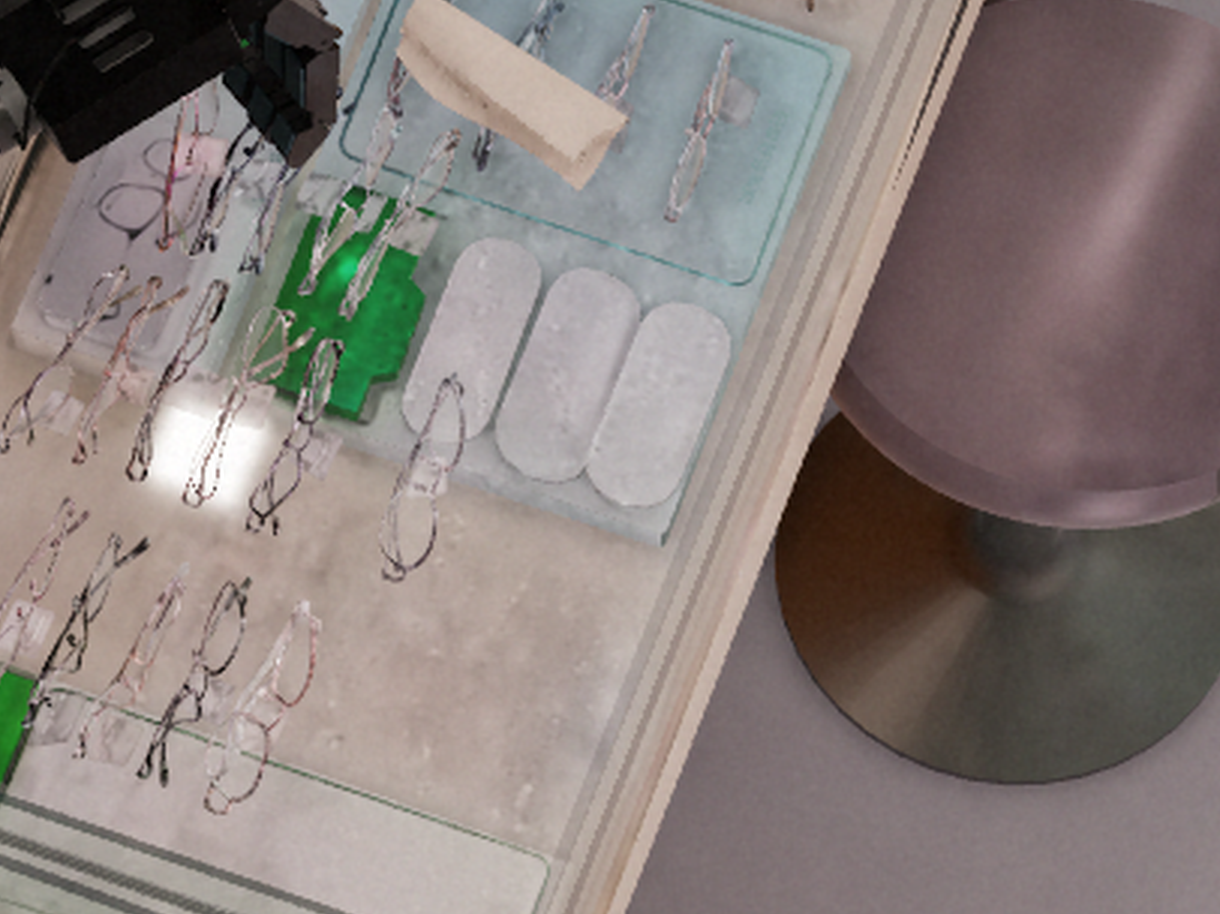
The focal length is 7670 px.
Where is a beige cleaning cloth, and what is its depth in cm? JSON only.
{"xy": [560, 136], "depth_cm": 459.0}
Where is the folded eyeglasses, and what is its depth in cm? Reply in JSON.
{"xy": [265, 347], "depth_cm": 450.5}
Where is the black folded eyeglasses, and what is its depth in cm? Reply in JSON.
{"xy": [55, 726], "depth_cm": 442.8}
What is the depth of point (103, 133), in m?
4.41
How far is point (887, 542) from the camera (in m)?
5.49
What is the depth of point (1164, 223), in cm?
501.7
